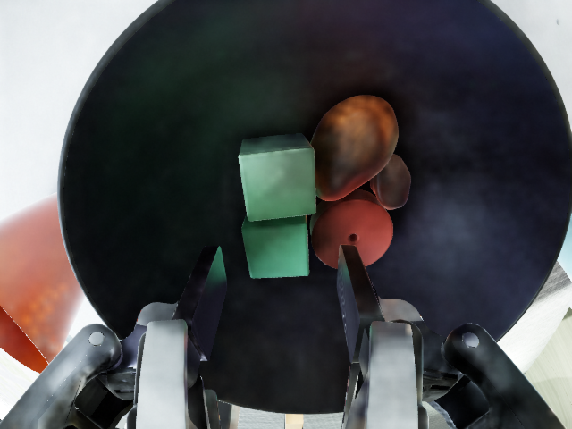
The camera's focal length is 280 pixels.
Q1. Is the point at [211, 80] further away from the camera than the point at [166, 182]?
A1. no

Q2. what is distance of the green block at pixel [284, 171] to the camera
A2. 92 mm

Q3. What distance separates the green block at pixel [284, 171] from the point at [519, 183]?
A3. 89 mm

